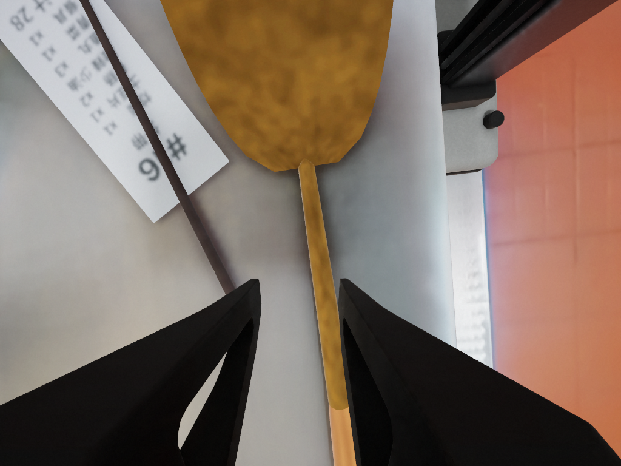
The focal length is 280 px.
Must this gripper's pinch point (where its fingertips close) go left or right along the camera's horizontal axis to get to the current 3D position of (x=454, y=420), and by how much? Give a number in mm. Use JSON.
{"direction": "right", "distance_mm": 21}

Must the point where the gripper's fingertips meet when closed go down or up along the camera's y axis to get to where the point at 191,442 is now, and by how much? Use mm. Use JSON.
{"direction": "down", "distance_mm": 32}

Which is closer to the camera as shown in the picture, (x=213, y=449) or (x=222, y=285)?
(x=213, y=449)

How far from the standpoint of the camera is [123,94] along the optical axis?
0.151 meters

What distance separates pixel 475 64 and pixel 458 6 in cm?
30.1

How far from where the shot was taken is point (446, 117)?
28.93 inches

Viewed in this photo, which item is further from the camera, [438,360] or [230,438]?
[230,438]

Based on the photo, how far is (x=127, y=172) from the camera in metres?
0.156

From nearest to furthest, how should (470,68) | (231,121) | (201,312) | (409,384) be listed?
1. (409,384)
2. (201,312)
3. (231,121)
4. (470,68)

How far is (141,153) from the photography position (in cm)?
15.4

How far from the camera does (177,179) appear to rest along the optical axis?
15.3 cm

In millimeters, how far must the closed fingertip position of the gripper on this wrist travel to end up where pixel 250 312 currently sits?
23

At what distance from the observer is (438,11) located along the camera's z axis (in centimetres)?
70.2

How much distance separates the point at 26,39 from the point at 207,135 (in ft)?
0.348

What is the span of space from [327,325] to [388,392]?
0.108 meters

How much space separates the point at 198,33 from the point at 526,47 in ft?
1.973

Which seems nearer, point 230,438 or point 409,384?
point 409,384

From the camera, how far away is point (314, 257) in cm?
15.0

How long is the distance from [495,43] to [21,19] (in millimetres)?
602

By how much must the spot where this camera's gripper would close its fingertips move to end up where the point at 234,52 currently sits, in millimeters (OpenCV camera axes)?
(-28, -98, 9)

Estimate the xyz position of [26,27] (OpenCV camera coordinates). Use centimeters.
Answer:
(-15.0, -10.8, 14.7)

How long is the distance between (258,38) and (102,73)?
98 mm

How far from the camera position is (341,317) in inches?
3.90

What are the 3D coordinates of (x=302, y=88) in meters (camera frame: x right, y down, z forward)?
(-0.004, -0.066, 0.127)

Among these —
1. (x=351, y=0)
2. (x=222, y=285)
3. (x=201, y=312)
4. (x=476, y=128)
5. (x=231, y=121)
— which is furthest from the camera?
(x=476, y=128)

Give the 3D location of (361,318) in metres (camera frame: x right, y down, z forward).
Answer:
(0.012, 0.020, 0.066)

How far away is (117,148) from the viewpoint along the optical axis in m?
0.154
